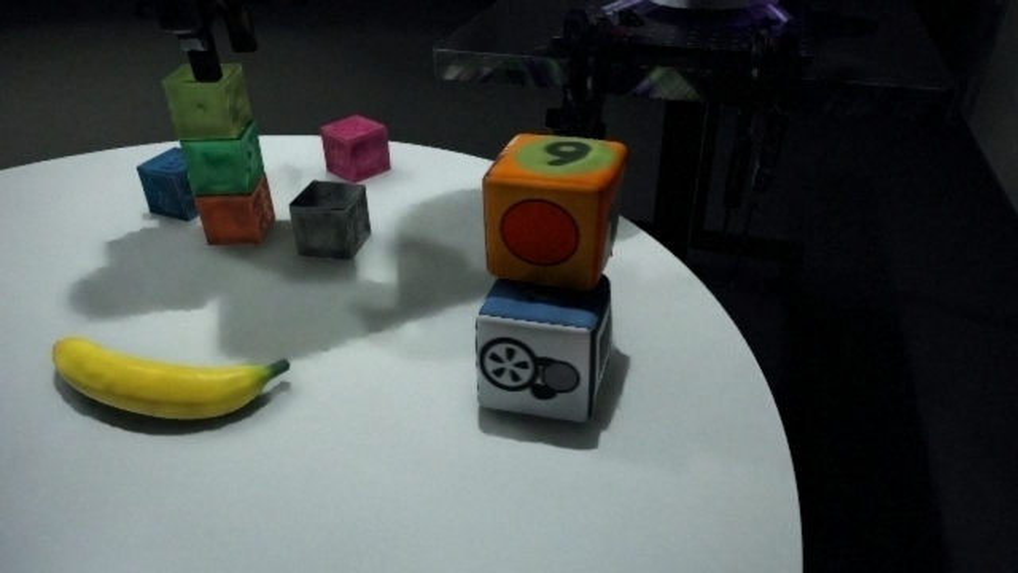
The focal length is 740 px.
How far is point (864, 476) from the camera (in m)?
1.41
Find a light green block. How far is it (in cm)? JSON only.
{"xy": [212, 110], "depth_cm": 64.8}
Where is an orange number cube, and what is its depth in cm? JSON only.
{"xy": [549, 225], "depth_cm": 46.5}
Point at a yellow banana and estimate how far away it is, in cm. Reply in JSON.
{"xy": [159, 389], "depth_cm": 49.3}
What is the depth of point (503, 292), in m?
0.49
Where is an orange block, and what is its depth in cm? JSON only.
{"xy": [218, 214], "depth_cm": 70.1}
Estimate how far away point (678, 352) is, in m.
0.56
